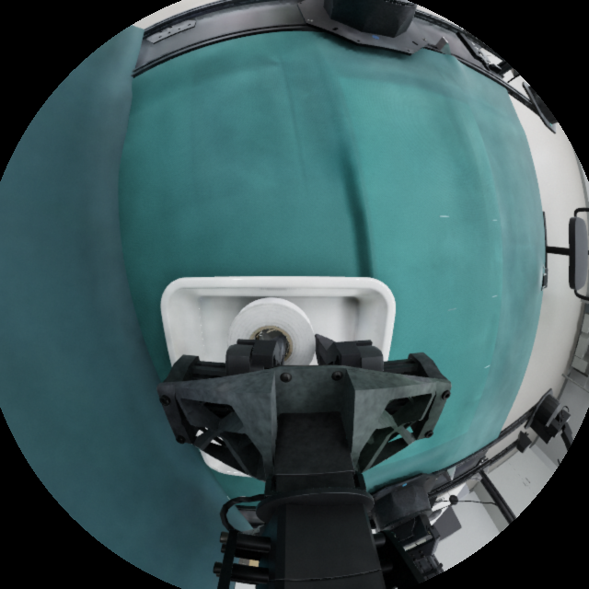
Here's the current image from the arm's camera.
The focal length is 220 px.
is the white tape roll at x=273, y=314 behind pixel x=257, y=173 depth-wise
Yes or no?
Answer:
no
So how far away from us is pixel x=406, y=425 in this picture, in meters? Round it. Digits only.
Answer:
0.09
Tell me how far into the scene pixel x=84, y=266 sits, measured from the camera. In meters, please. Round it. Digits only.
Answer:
0.16
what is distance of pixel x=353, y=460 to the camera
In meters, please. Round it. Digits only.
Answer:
0.06
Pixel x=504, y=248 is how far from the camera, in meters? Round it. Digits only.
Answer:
0.22
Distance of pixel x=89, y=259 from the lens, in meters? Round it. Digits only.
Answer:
0.17
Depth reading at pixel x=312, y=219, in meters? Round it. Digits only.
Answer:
0.21
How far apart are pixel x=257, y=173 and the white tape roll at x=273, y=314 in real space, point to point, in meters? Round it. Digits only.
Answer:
0.15
